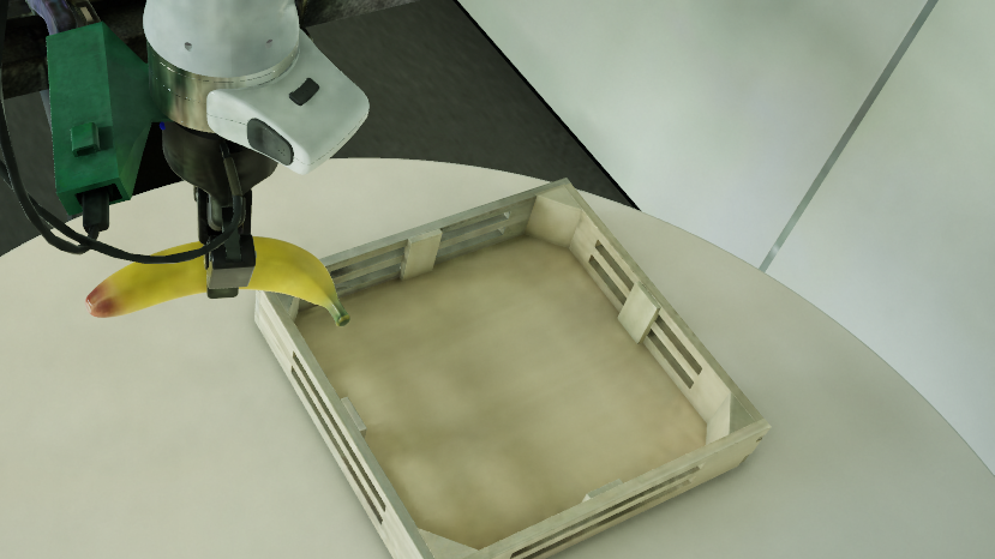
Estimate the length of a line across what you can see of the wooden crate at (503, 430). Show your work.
Real span ~ 28.8 cm
Edges: (436, 220), (593, 534)
Span in the image = sqrt((593 - 436)**2 + (534 - 220)**2) = 351 px
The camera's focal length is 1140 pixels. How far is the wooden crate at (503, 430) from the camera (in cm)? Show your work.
Distance = focal length * real span / span in the image = 1140 * 28.8 / 351 = 93.5 cm
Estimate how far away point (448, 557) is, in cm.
76.9
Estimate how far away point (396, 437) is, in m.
0.878
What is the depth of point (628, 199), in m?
2.127
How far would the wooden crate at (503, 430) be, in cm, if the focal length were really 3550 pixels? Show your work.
Distance = focal length * real span / span in the image = 3550 * 28.8 / 351 = 291.3 cm
